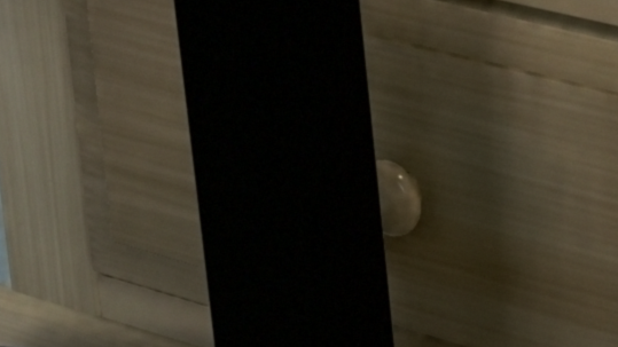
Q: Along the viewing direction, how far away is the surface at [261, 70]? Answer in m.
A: 2.15 m.
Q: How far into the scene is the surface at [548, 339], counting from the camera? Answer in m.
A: Around 2.32 m.
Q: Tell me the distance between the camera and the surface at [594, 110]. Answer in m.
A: I'd say 2.25 m.
